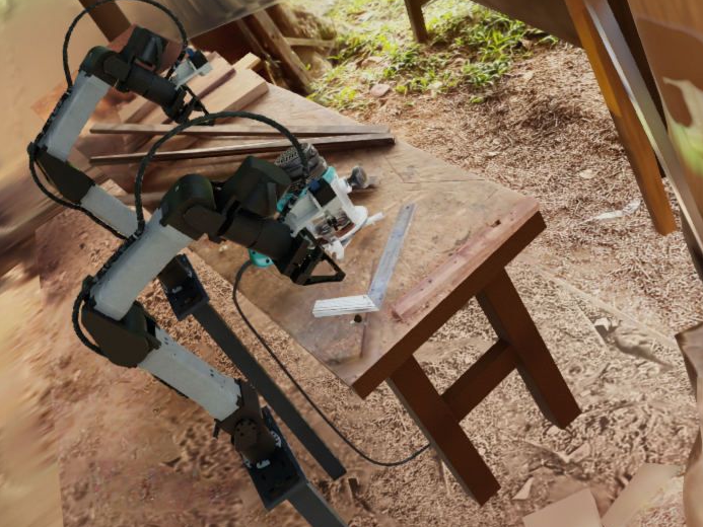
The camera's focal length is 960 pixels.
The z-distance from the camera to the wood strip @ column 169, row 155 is 2.5 meters.
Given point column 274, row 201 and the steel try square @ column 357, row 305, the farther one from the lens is the steel try square @ column 357, row 305.
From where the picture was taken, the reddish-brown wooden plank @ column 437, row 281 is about 1.8 meters away.
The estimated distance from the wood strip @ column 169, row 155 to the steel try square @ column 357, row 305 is 0.9 meters.
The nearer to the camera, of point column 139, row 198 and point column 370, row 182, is point column 139, row 198.
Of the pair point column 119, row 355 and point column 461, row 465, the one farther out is point column 461, row 465.
